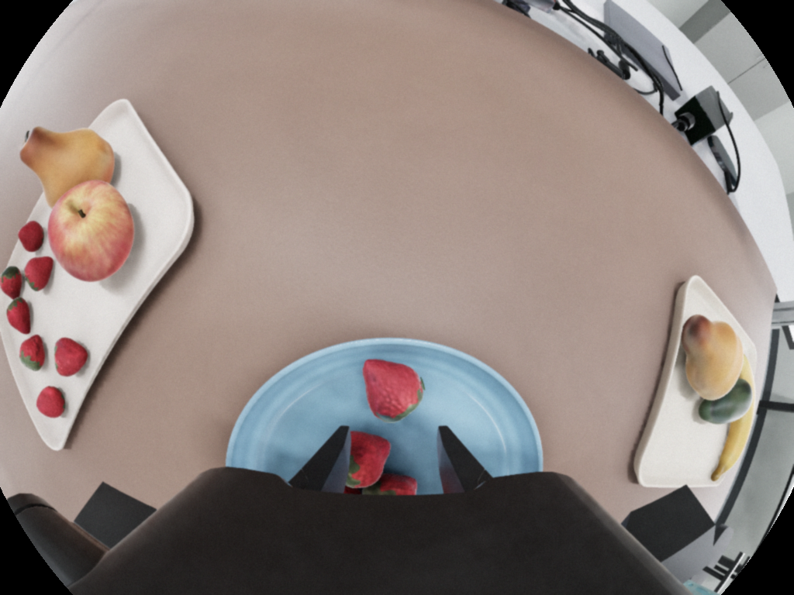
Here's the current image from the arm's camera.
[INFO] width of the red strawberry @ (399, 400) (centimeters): 3.2
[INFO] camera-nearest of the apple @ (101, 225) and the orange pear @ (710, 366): apple
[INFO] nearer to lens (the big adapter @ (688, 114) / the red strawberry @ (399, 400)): red strawberry
